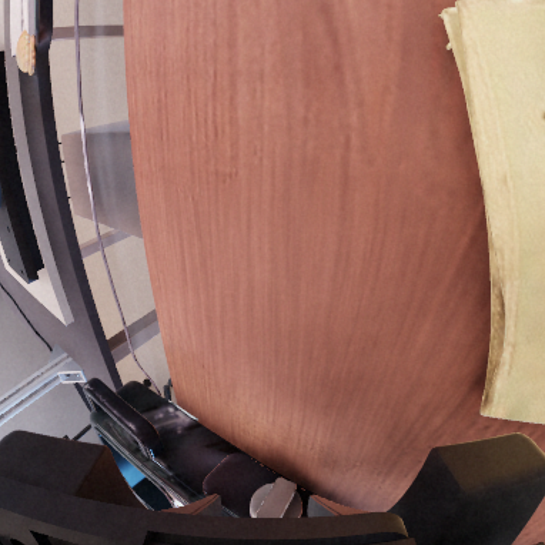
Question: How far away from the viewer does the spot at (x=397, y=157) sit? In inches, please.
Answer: roughly 3.0 inches

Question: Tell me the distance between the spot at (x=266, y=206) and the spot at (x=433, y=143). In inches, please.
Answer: roughly 2.1 inches

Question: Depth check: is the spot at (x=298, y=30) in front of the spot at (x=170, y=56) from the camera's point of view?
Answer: yes

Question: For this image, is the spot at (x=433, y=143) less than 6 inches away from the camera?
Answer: yes

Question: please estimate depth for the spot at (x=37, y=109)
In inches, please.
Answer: roughly 7.0 inches

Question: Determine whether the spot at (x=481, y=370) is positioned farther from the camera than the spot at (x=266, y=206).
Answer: no

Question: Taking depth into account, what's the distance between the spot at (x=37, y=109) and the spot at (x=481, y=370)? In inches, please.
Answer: roughly 10.7 inches

